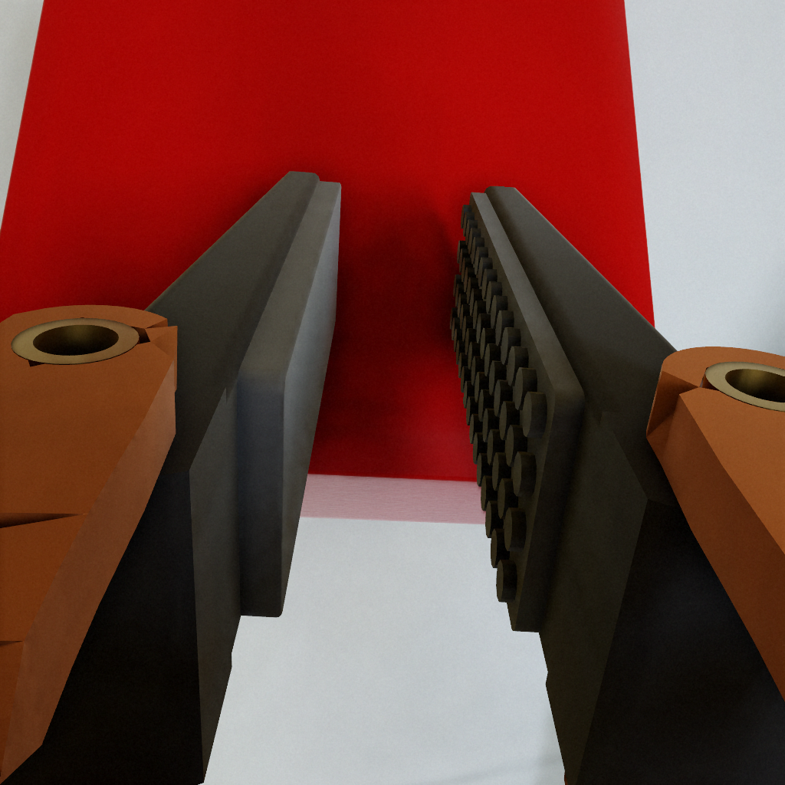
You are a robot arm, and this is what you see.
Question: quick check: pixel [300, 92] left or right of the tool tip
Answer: Left

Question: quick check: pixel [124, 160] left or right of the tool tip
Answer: Left

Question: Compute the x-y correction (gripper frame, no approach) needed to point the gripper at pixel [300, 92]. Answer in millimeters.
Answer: 15 millimeters left and 19 millimeters up

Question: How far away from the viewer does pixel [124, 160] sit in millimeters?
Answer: 120 millimeters

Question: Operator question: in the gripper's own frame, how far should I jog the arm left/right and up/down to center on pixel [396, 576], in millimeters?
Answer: 1 millimeter right and 142 millimeters down

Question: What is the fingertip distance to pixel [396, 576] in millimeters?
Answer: 179 millimeters

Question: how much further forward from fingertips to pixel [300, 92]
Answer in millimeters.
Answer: 30 millimeters

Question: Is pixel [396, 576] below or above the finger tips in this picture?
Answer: Below

